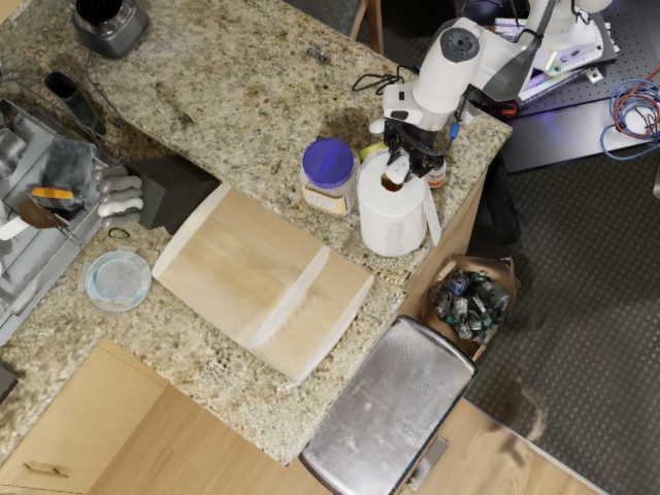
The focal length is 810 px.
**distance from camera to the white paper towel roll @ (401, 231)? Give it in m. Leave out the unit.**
1.7

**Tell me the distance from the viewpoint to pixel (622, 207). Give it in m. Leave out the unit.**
2.9

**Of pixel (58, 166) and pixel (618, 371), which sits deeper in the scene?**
pixel (618, 371)

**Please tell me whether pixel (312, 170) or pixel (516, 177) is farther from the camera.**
pixel (516, 177)

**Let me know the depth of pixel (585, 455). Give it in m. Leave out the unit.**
2.6

